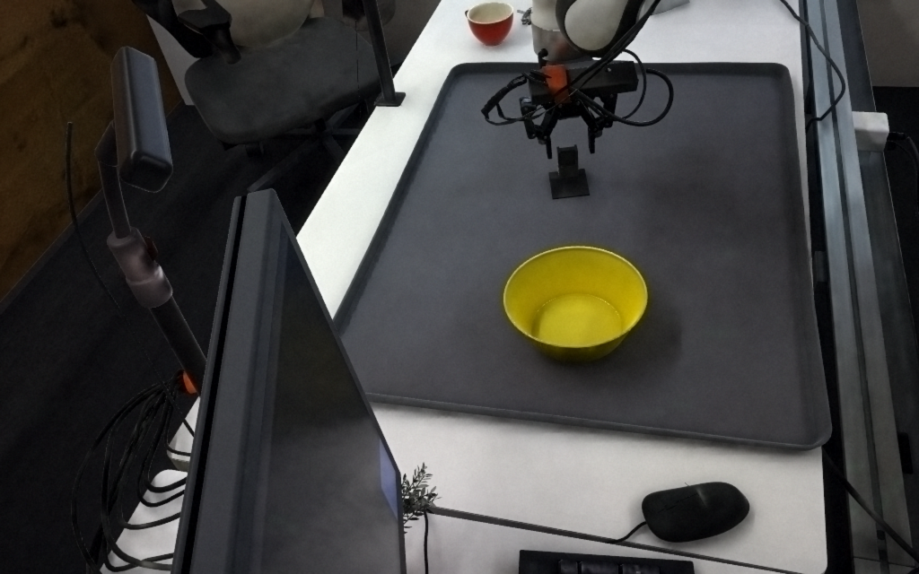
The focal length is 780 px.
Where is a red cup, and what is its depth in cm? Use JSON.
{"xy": [491, 20], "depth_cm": 161.6}
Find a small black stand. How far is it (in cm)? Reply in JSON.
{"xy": [572, 181], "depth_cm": 122.8}
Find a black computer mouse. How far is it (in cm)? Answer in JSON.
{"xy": [721, 501], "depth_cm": 78.8}
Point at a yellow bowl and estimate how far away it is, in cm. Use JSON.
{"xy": [545, 293], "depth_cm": 104.6}
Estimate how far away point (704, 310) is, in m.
1.009
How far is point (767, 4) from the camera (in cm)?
156.5
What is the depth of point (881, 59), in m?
2.525
